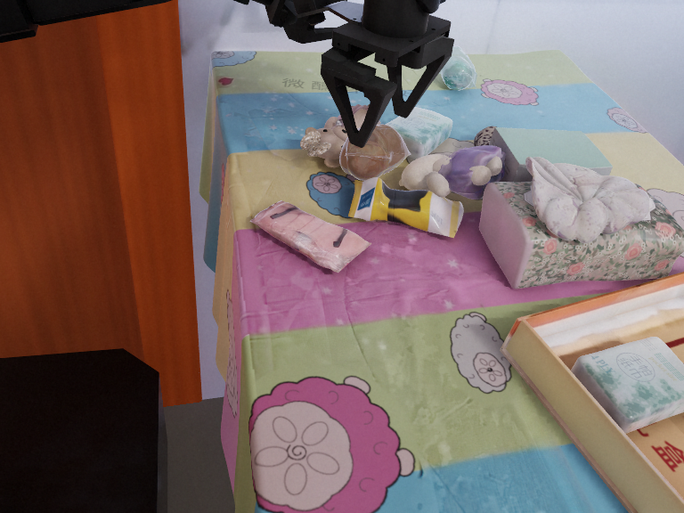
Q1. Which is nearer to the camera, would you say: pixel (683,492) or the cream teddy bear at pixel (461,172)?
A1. Pixel (683,492) is closest.

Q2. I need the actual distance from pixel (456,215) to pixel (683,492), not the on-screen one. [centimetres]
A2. Close to 28.9 cm.

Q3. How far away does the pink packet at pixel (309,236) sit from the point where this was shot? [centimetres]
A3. That's 54.8 cm.

